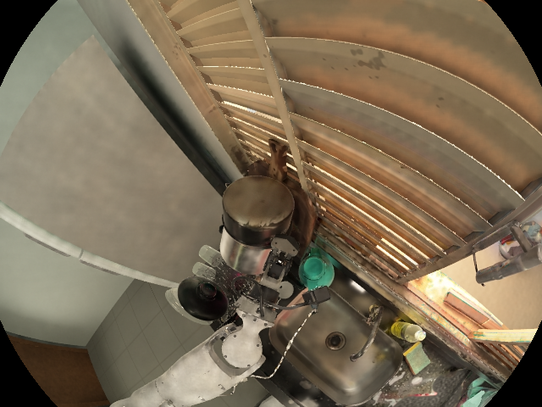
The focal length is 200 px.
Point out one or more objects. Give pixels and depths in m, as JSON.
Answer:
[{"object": "black pan lid", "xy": [205, 300], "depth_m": 0.558}, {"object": "yellow detergent bottle", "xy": [407, 332], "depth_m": 0.382}, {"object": "window shutter", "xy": [453, 80], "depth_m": 0.081}, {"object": "drinking glass", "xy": [213, 254], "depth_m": 0.736}, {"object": "cooking pot", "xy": [251, 207], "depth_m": 0.432}, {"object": "tap spout", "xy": [352, 359], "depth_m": 0.371}]

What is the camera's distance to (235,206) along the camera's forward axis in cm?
43.0

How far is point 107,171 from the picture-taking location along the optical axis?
0.541m

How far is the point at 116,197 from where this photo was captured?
61.1cm

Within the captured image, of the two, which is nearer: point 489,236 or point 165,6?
point 489,236

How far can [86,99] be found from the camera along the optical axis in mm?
366

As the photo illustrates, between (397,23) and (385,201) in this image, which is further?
(385,201)

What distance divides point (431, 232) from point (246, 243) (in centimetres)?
36.7

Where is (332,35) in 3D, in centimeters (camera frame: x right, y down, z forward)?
(5.8, -15.9, 13.9)

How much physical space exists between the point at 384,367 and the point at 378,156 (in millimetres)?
853

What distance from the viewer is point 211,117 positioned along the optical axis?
0.550 m

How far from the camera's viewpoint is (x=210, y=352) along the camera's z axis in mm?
291

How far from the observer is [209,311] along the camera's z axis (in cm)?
53.9

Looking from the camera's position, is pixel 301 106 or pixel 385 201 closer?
pixel 301 106

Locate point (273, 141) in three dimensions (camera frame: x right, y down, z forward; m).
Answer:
(0.005, -0.142, 0.448)

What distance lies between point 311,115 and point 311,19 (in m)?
0.147

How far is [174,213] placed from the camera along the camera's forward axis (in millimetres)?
867

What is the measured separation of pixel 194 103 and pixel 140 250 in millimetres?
724
